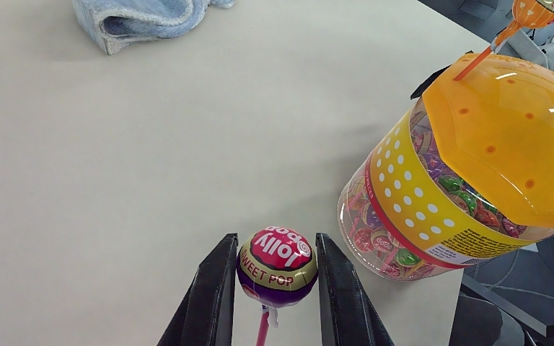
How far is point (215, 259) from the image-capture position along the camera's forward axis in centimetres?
10.0

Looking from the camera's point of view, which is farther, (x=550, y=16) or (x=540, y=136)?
(x=540, y=136)

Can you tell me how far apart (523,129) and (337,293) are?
0.192 m

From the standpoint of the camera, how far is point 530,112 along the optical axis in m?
0.211

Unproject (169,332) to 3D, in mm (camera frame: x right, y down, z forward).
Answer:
(-27, 40, 85)

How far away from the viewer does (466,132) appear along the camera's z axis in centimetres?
21.6

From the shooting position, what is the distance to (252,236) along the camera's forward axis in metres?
0.109

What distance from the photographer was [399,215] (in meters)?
0.283

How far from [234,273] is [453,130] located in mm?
181

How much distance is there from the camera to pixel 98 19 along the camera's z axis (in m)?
0.378

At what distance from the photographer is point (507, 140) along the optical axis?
0.207m

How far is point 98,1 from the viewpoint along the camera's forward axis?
0.383 m

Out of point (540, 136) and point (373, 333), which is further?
point (540, 136)

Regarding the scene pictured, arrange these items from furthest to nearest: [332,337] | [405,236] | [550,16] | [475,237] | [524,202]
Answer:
[405,236]
[475,237]
[524,202]
[550,16]
[332,337]

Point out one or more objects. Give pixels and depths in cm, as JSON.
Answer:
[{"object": "purple lollipop", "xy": [265, 267], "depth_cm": 9.8}, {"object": "orange lollipop", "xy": [521, 12], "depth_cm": 18.9}]

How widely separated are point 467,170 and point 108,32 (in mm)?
410

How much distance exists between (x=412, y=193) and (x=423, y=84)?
23.5 centimetres

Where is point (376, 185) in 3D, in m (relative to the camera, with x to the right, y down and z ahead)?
(0.089, 0.011, 0.304)
